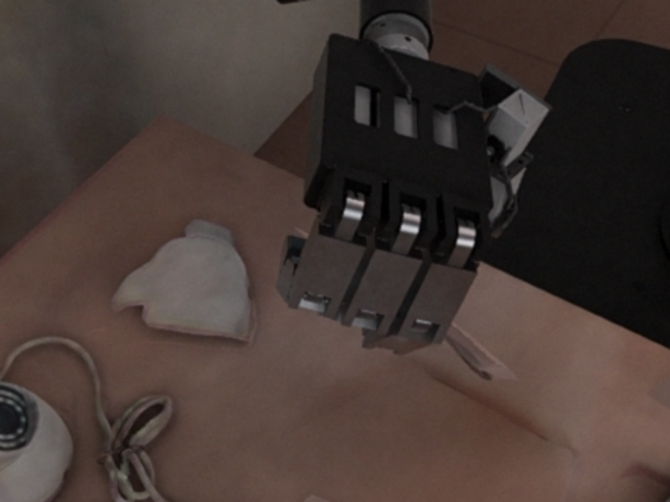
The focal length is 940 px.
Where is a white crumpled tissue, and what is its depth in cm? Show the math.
Position in the image: (200, 277)
Endpoints: (179, 331), (193, 219)
Span in the image = sqrt((193 - 179)**2 + (331 - 219)**2) = 113 px
Real span ~ 9.3 cm
Distance = focal length * real span / span in the image = 940 * 9.3 / 113 = 77.4 cm
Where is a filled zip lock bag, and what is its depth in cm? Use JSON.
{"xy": [459, 343], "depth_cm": 59.7}
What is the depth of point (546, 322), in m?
0.744
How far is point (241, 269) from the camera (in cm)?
76.2
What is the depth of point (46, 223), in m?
0.843
